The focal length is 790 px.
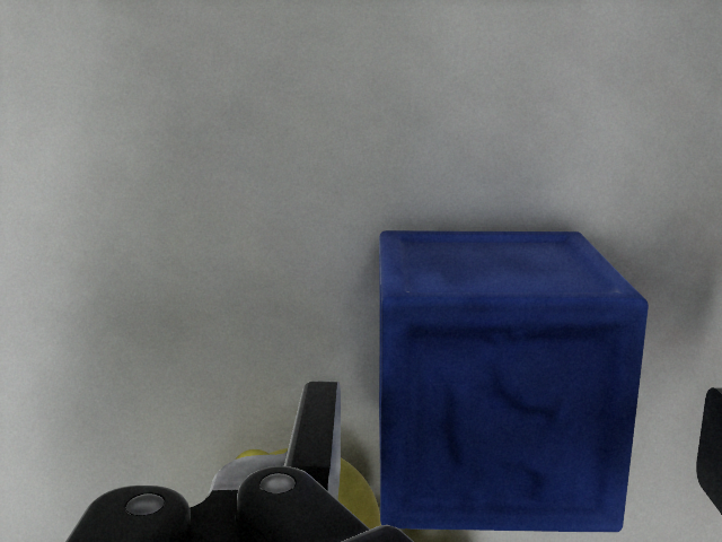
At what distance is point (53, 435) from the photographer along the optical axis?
0.226 m

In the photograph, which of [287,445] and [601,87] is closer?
[601,87]

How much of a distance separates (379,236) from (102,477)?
11.0 cm

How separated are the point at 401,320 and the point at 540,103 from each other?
0.248 feet

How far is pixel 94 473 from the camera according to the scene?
230 mm

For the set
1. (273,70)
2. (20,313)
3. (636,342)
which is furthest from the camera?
(20,313)

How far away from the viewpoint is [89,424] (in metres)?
0.225

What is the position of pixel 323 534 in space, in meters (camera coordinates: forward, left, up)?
(0.102, 0.005, -0.034)

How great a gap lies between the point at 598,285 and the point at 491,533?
102mm

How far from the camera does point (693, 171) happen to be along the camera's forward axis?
0.201 metres

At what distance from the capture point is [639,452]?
22.6cm

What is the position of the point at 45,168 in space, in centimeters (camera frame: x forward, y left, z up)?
(20.3, 8.1, 2.6)

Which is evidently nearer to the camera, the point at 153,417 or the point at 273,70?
the point at 273,70

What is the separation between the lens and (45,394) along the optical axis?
0.222 m

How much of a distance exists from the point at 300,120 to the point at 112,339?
80 mm

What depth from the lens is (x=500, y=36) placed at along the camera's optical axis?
192mm

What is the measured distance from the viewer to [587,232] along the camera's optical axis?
0.206 meters
